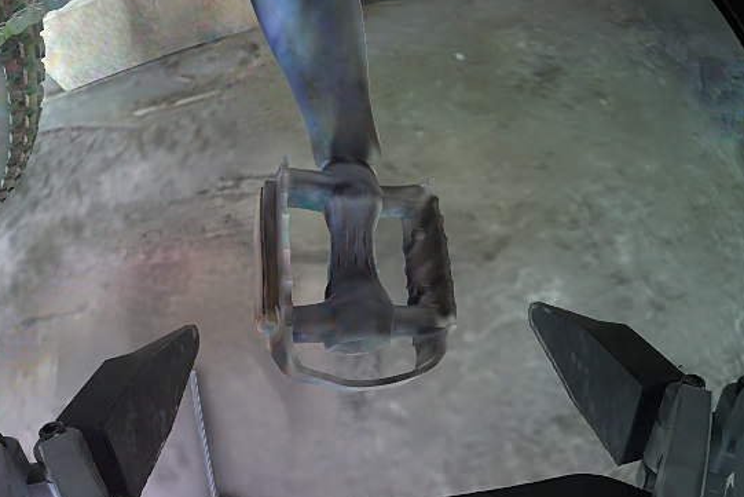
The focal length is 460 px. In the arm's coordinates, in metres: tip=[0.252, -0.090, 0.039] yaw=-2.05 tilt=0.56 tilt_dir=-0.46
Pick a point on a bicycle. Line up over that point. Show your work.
Bicycle: at (286, 8)
Going straight down, the gripper lands at: (363, 313)
Gap right in the image ≈ -0.017 m
Gap up in the image ≈ 0.085 m
Image right, in the arm's axes = (cos(yaw), sin(yaw)) = (cos(-2.05), sin(-2.05)) = (-0.461, -0.887)
Image up, in the arm's axes = (-sin(yaw), cos(yaw)) = (0.887, -0.461)
Move = gap right × image right + gap up × image up = -0.017 × (-0.461, -0.887) + 0.085 × (0.887, -0.461) = (0.083, -0.024) m
New position = tip + move = (0.252, -0.090) + (0.083, -0.024) = (0.335, -0.114) m
Distance to move = √(0.083² + (-0.024)²) = 0.086 m
Lined up before the move (within 0.02 m)? 0.086 ≥ 0.02, so no
